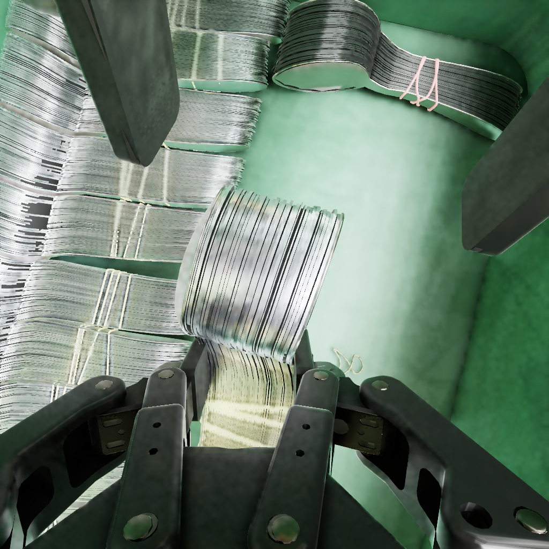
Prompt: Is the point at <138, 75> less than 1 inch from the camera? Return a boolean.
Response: false

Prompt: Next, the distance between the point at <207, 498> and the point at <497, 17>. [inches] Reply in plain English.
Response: That's roughly 12.8 inches.

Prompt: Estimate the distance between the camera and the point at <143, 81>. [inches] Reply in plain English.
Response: Around 2.6 inches.

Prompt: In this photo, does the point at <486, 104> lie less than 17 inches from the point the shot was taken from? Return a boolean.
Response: true

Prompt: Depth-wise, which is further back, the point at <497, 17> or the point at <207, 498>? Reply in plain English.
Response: The point at <497, 17> is farther.

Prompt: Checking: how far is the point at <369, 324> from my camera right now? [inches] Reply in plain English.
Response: Looks like 10.4 inches.

